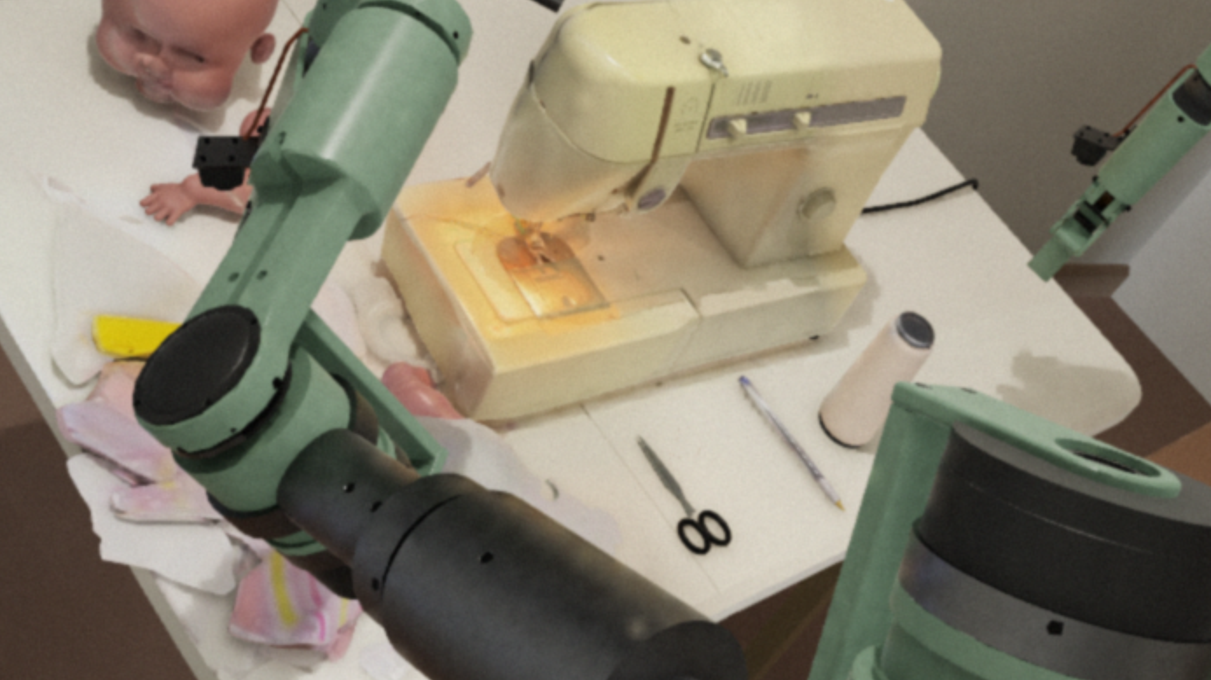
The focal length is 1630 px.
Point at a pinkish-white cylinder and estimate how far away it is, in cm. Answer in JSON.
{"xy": [851, 427], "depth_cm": 134.8}
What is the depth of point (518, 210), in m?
1.139
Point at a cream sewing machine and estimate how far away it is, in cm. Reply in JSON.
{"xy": [600, 278], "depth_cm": 124.4}
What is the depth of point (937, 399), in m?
0.450
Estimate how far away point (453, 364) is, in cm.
118.1
